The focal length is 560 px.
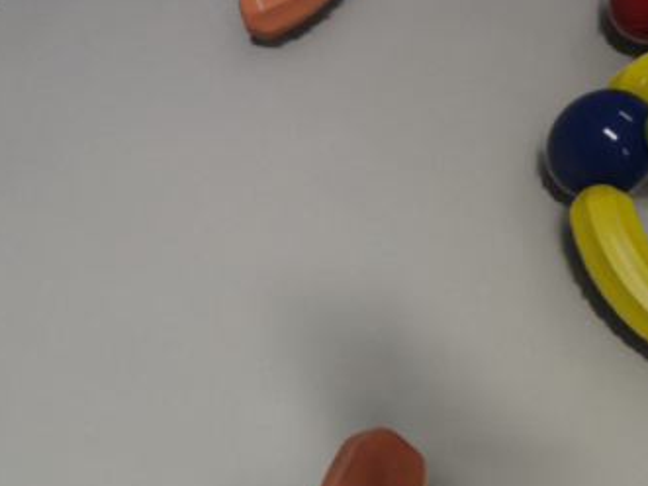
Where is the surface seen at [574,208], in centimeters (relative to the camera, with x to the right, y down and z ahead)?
(7.9, -1.0, 17.1)

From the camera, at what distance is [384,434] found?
10.1 centimetres

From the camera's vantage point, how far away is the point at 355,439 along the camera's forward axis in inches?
4.06

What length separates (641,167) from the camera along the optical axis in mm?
166

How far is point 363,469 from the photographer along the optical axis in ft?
0.315

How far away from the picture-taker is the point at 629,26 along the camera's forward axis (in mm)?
202

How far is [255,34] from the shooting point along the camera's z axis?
0.713 feet

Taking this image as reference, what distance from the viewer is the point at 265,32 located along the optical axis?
0.703 feet

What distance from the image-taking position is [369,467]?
0.096 metres

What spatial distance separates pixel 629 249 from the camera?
0.514 ft
